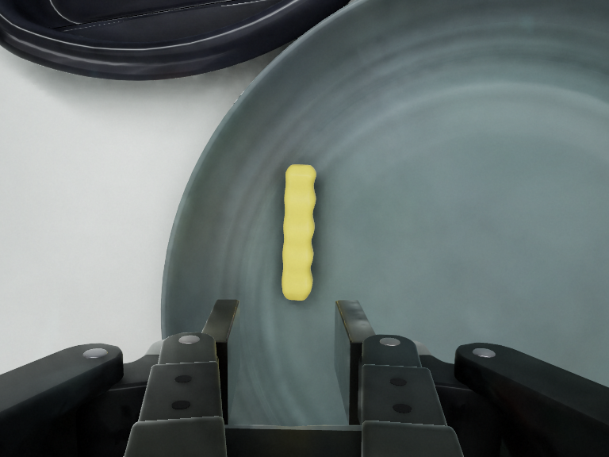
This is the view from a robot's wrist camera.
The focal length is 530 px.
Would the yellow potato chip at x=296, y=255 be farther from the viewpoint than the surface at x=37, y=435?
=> yep
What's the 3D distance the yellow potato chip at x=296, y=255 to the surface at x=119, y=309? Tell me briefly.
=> Just about 9.0 centimeters.
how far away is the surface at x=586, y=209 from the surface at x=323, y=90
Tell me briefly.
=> Estimated: 10.9 centimeters.
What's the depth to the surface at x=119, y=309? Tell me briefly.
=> Estimated at 23.3 centimeters.
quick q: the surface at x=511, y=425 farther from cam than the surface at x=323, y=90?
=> nope
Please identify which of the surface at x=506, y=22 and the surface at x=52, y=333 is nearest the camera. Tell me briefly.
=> Closer: the surface at x=506, y=22
